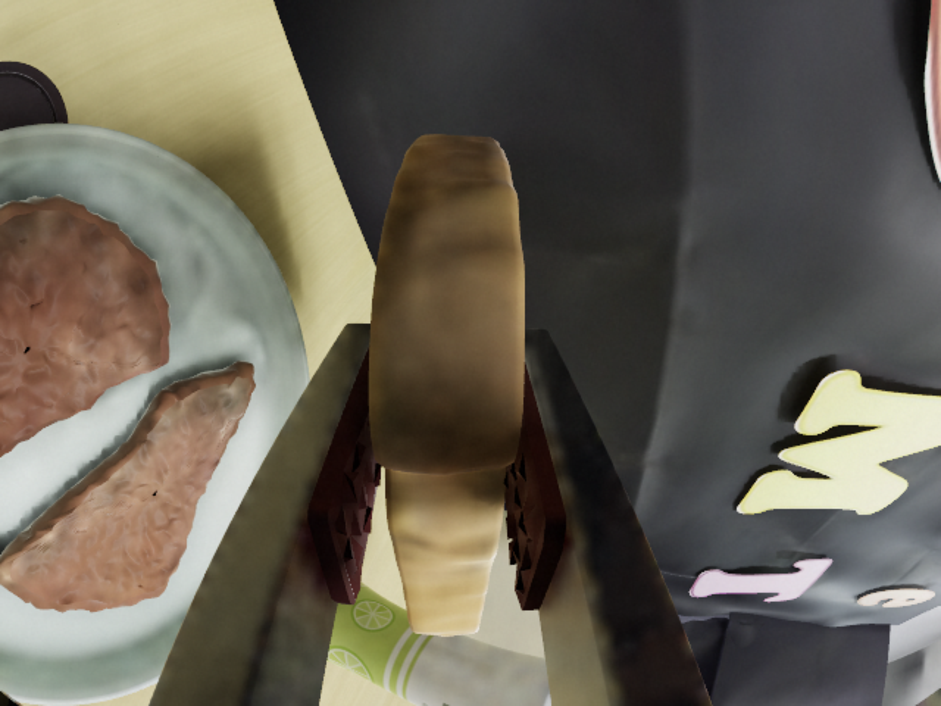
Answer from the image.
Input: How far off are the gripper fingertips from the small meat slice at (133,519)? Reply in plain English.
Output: The small meat slice at (133,519) sits 14.5 centimetres from the gripper's fingertips.
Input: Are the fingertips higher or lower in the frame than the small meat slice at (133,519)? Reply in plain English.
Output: In the frame, the fingertips appear higher than the small meat slice at (133,519).
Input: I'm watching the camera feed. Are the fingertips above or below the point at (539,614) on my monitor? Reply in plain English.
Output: The fingertips appear above the point at (539,614) in the image.
